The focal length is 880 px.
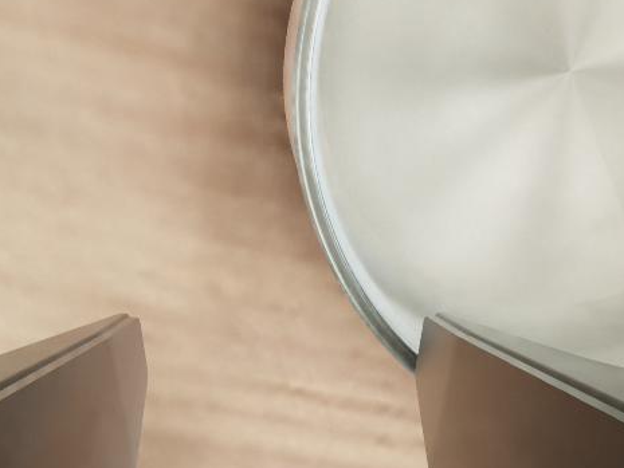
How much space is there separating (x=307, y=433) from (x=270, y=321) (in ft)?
0.070

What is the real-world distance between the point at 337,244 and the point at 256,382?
0.046m

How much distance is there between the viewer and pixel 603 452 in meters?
0.053

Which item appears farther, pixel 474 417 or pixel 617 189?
pixel 617 189

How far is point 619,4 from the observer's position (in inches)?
5.46

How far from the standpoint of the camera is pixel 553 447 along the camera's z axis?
0.061 m

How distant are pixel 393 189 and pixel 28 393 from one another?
8.7 centimetres

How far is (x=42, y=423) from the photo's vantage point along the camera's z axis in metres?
0.064

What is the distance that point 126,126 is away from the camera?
0.428 ft

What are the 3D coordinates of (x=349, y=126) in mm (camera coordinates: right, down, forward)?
(6, -16, 135)

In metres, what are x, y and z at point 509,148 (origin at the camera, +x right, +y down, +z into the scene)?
(0.031, -0.014, 0.141)

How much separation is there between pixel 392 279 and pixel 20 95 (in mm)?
64

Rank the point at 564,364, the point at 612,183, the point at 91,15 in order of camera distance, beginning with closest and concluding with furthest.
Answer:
the point at 564,364, the point at 91,15, the point at 612,183

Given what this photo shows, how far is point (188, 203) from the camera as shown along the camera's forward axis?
0.135 meters

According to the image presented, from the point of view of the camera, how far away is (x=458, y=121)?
138 millimetres

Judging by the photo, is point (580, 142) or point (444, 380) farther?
point (580, 142)

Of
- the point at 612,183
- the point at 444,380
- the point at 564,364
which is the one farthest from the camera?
the point at 612,183

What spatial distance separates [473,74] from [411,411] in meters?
0.057

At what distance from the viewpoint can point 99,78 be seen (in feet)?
0.420

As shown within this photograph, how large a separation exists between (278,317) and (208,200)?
0.074 ft

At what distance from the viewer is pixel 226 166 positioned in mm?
135

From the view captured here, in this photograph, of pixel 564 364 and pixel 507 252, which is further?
pixel 507 252

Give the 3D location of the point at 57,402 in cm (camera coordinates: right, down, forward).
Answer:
(-2.0, 1.3, 6.7)
